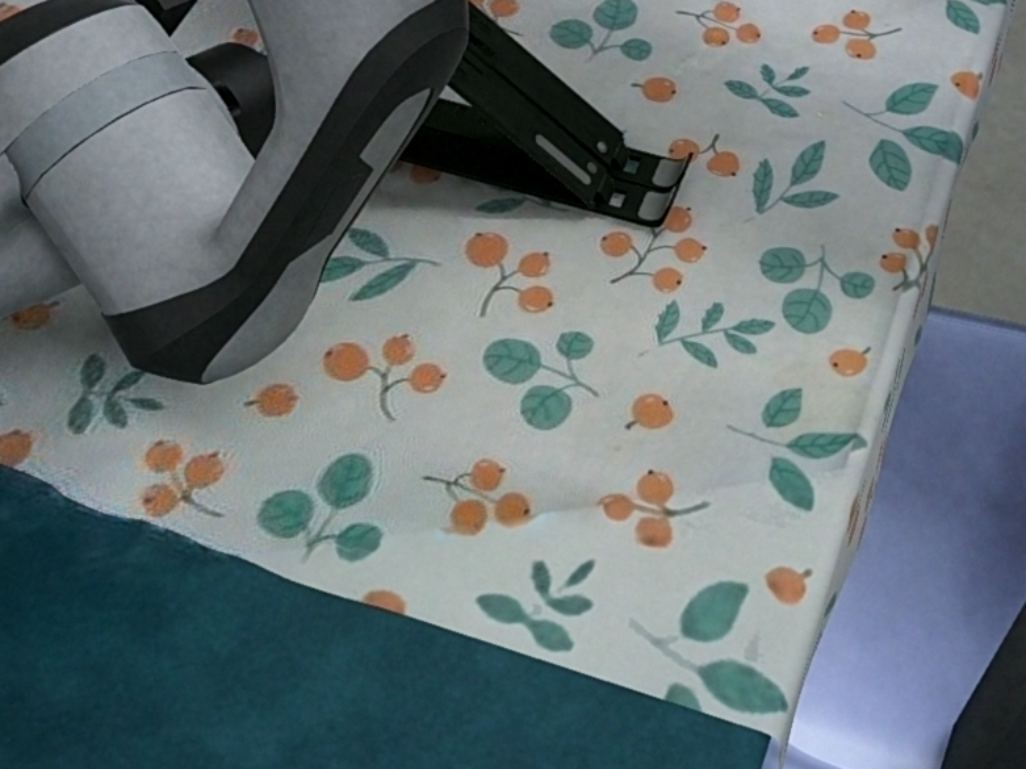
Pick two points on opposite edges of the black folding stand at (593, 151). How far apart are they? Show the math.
Real span ~ 16.5 cm
Edges: (449, 87), (678, 189)
Apparent span = sqrt((678 - 449)**2 + (189 - 87)**2) = 251 px
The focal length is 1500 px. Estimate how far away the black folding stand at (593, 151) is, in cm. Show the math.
Depth = focal length * real span / apparent span = 1500 * 16.5 / 251 = 98.6 cm
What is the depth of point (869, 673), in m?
1.214
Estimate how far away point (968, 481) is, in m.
1.323
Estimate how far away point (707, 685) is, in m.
0.782
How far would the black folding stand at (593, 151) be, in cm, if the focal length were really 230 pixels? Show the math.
Depth = focal length * real span / apparent span = 230 * 16.5 / 251 = 15.1 cm
